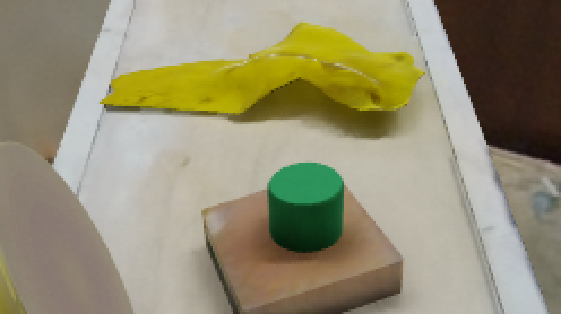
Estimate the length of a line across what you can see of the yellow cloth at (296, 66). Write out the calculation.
True span: about 15.7 cm
Edge pixels: (135, 71), (413, 63)
Apparent span = sqrt((413 - 135)^2 + (71 - 63)^2) = 278 px
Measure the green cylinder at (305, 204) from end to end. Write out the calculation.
True span: about 3.5 cm
Edge pixels: (305, 162), (305, 252)
Apparent span = 252 - 162 = 90 px
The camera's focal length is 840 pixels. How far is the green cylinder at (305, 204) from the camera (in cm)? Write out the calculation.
Distance = focal length * true span / apparent span = 840 * 3.5 / 90 = 32.7 cm
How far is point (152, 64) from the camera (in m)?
0.495
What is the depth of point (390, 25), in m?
0.517
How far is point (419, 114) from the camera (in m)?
0.435
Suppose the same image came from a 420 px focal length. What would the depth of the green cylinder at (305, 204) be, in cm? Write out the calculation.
Distance = focal length * true span / apparent span = 420 * 3.5 / 90 = 16.3 cm
